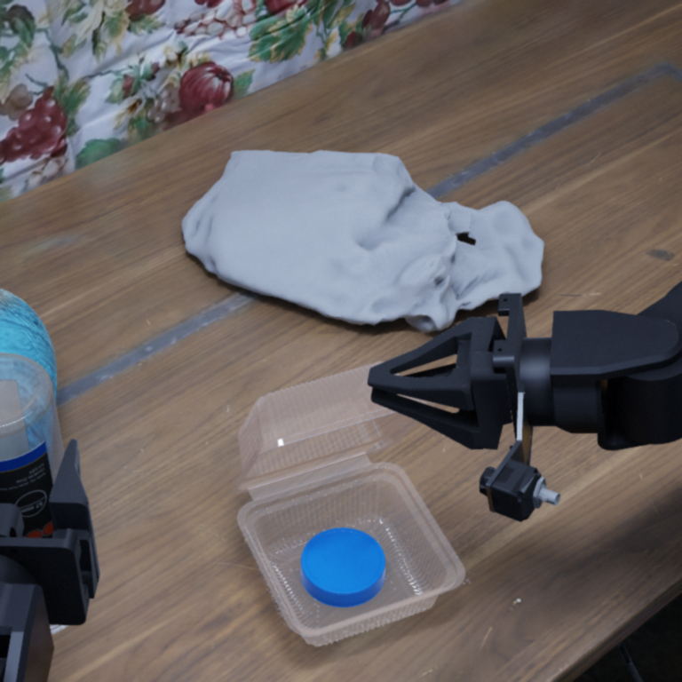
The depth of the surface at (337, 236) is 1.30 metres.
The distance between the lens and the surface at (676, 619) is 2.13 metres.
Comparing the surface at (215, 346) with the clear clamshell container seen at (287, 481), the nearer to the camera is the clear clamshell container seen at (287, 481).
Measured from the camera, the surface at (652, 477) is 1.16 metres away.
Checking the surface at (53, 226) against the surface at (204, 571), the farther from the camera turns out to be the surface at (53, 226).
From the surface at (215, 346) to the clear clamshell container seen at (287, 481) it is 0.21 metres.
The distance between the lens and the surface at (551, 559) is 1.10 metres.
